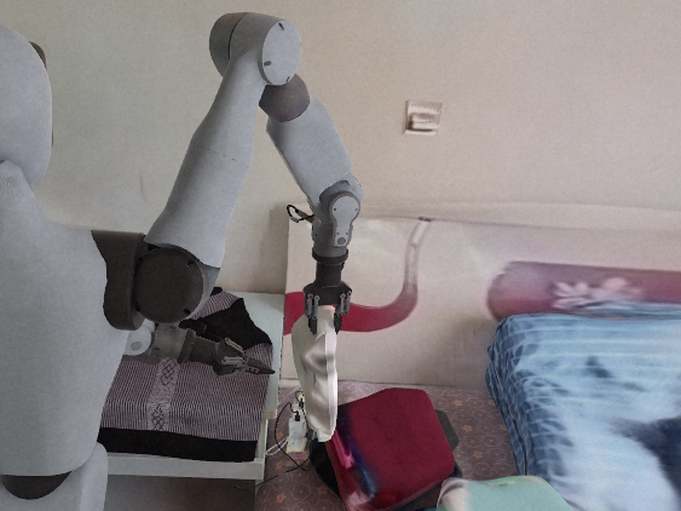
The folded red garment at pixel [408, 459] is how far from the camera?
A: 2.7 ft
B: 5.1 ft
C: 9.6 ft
B
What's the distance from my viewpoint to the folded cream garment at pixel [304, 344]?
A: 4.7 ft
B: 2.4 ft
A
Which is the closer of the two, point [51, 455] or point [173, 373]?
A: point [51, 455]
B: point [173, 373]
A
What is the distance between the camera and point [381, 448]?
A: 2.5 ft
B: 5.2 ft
B
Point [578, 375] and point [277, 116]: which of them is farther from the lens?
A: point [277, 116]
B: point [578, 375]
B
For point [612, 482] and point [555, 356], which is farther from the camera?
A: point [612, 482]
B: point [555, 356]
B
